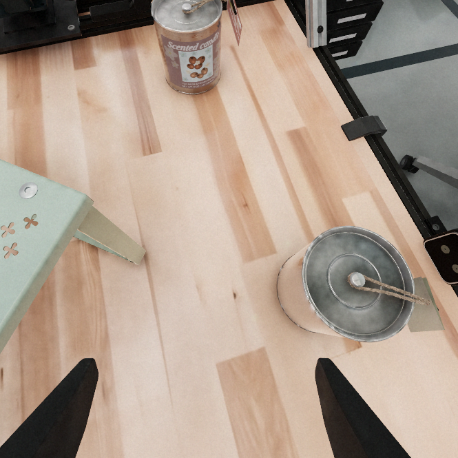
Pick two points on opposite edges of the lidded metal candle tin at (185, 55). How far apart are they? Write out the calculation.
Real span ≈ 7.1 cm
Edges: (161, 57), (221, 53)
Span in the image = √((221 - 161)² + (57 - 53)²) = 60 px
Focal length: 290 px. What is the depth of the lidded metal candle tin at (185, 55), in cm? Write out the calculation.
Depth = focal length × real span / span in the image = 290 × 7.1 / 60 = 34.3 cm
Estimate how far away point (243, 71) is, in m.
0.388
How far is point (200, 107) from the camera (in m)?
0.364
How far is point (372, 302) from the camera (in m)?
0.194
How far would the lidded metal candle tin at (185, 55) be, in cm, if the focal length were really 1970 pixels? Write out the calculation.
Depth = focal length × real span / span in the image = 1970 × 7.1 / 60 = 233.1 cm
